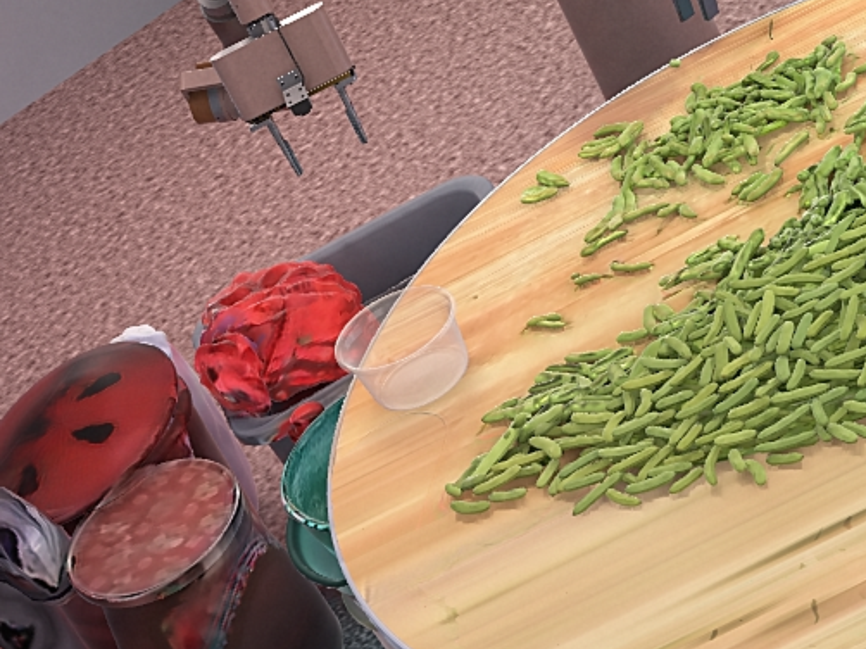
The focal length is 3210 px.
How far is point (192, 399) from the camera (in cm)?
450.7
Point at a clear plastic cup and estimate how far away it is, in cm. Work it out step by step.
Pixel: (426, 339)
Endpoints: (345, 370), (460, 331)
Size in pixels = √((460 - 345)² + (370 - 331)²) = 121 px
True size ≈ 12.4 cm
Depth = focal length · true size / size in pixels = 3210 · 12.4 / 121 = 329.0 cm
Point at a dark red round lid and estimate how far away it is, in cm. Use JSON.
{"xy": [128, 406], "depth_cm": 431.3}
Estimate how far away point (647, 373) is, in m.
3.11
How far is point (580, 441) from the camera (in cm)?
308.1
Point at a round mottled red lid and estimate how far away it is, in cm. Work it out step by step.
Pixel: (142, 546)
Endpoints: (75, 590), (238, 480)
Size in pixels = √((238 - 75)² + (590 - 480)²) = 197 px
True size ≈ 24.9 cm
Depth = focal length · true size / size in pixels = 3210 · 24.9 / 197 = 405.7 cm
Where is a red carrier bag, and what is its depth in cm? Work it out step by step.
Pixel: (259, 335)
Endpoints: (195, 369), (360, 293)
Size in pixels = √((360 - 195)² + (369 - 293)²) = 182 px
True size ≈ 24.0 cm
Depth = focal length · true size / size in pixels = 3210 · 24.0 / 182 = 423.3 cm
